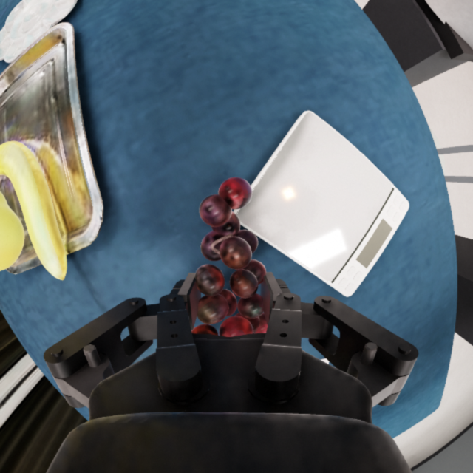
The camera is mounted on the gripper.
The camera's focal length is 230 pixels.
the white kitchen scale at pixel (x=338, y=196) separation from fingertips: 10.5 centimeters
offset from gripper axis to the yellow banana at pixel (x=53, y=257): Left: 14.8 centimeters, up: 1.7 centimeters
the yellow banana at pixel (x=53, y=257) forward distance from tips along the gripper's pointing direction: 0.7 centimeters
